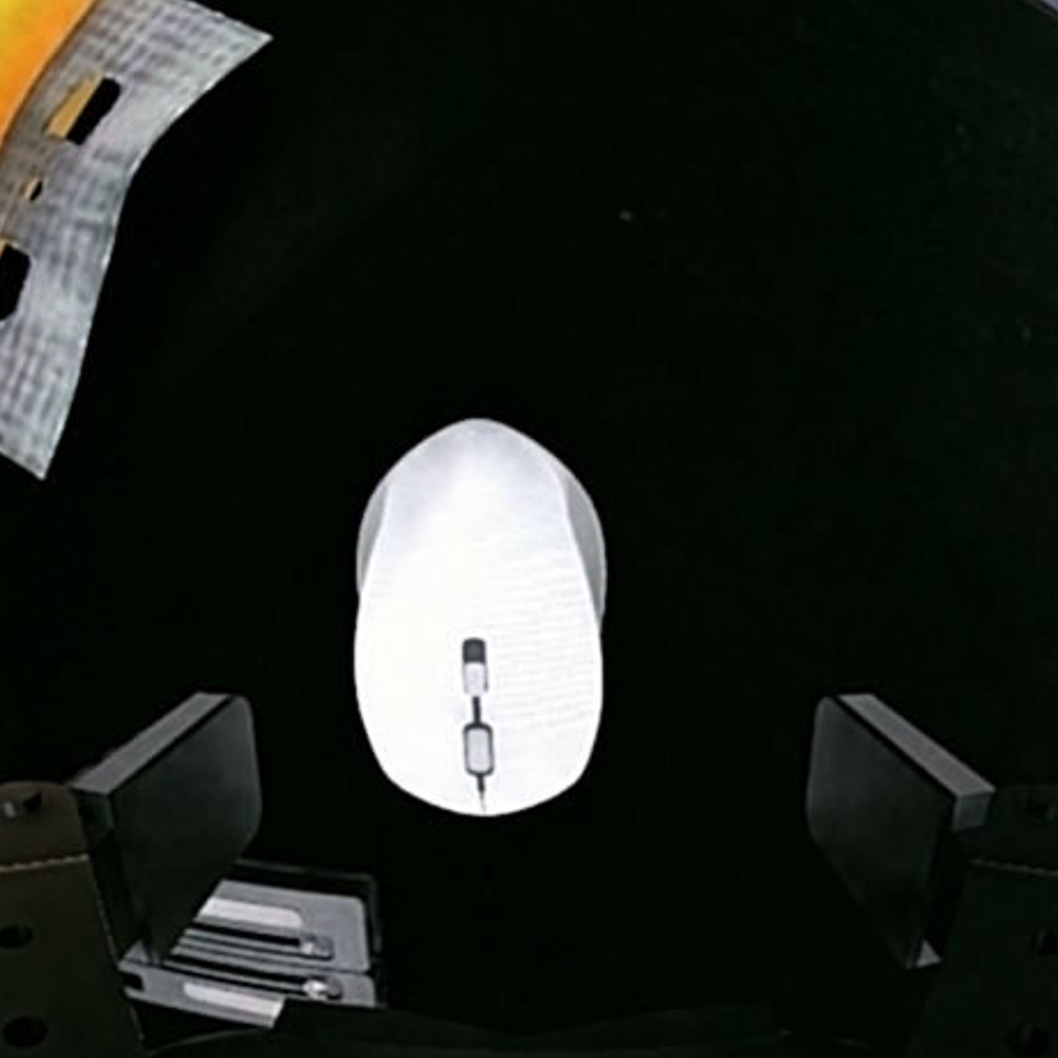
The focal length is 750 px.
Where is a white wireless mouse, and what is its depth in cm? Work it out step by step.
Location: (516, 649)
Edge pixels: (358, 613), (602, 619)
Size in the image = sqrt((602 - 358)**2 + (619 - 613)**2) = 244 px
Actual size ~ 5.6 cm
Distance from the camera = focal length * actual size / size in the image = 750 * 5.6 / 244 = 17.2 cm
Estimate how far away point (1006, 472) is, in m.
0.20
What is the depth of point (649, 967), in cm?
20.3
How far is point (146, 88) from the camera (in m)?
0.14
